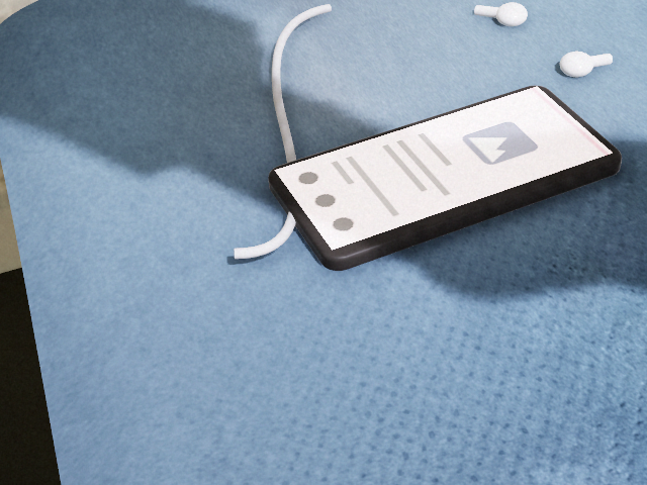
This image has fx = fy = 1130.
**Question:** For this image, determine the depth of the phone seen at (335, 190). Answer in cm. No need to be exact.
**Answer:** 54

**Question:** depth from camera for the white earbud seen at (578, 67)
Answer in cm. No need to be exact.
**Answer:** 61

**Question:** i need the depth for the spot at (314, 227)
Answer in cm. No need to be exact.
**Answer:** 52

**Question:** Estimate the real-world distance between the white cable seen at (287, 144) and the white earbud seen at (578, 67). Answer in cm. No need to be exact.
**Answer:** 16

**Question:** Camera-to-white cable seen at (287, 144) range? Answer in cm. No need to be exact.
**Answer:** 57

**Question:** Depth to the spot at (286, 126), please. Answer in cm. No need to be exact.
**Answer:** 59

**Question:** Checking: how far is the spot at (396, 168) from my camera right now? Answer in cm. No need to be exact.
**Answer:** 55

